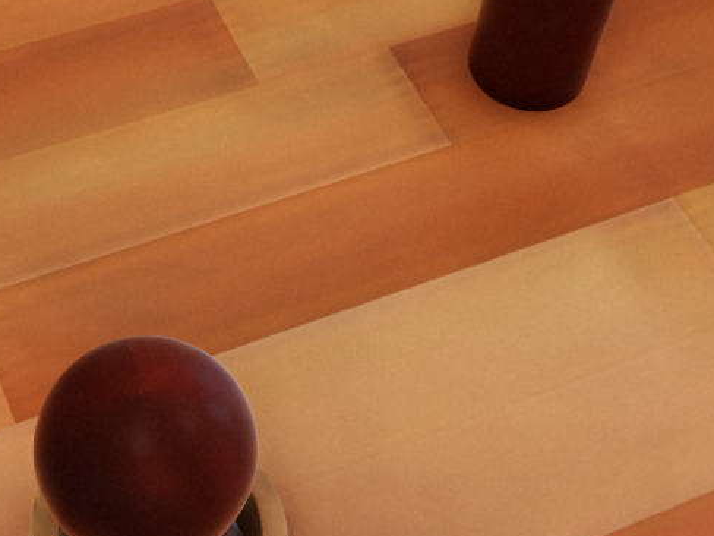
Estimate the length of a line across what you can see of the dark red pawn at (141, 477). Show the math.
Real size ≈ 2.9 cm
Edges: (35, 477), (254, 477)
Size in pixels = 254 - 35 = 219 px
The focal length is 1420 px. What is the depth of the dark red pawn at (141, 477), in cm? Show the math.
Distance = focal length × real size / size in pixels = 1420 × 2.9 / 219 = 18.8 cm
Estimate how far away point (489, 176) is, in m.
0.30
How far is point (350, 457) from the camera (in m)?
0.26
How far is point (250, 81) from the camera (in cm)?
31.2
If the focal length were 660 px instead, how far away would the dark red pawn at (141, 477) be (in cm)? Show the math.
Distance = focal length × real size / size in pixels = 660 × 2.9 / 219 = 8.7 cm
